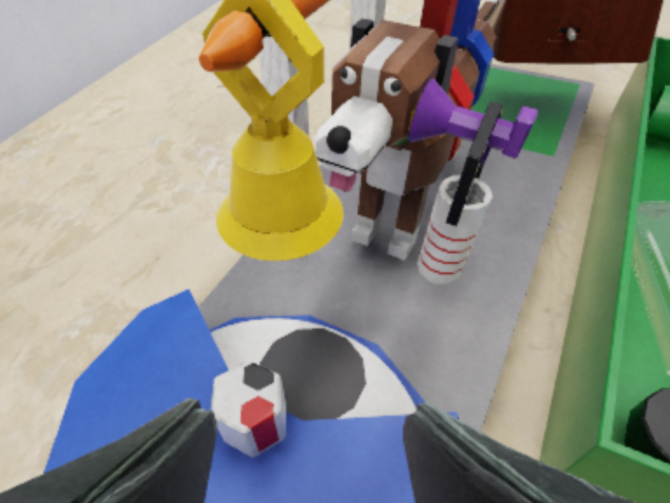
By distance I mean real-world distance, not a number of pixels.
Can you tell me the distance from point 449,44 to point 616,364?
14.2 centimetres

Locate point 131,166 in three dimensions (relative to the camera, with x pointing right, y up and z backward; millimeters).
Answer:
(-181, 73, -395)

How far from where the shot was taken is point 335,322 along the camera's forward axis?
27.2 cm

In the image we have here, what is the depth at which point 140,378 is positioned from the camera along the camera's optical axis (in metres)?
0.198

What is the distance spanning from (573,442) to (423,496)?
0.124 m

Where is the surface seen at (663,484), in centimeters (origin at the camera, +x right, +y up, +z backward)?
(11.5, -8.3, -16.4)

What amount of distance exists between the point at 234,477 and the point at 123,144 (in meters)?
0.351

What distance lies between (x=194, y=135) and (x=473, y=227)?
310 mm

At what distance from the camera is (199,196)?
367 mm

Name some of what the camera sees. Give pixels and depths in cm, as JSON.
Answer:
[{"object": "funnel", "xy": [437, 121], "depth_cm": 18.2}, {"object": "dog", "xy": [388, 103], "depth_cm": 18.0}, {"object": "bell", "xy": [276, 161], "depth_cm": 11.7}]

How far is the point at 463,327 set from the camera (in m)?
0.271

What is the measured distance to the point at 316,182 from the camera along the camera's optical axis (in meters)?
0.128

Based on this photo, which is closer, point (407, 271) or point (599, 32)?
point (407, 271)

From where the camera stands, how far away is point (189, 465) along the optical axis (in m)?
0.087

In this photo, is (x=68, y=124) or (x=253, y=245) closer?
(x=253, y=245)

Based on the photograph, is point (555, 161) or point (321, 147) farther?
point (555, 161)

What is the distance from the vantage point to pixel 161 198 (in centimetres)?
36.6

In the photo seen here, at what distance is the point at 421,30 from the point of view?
0.627 feet
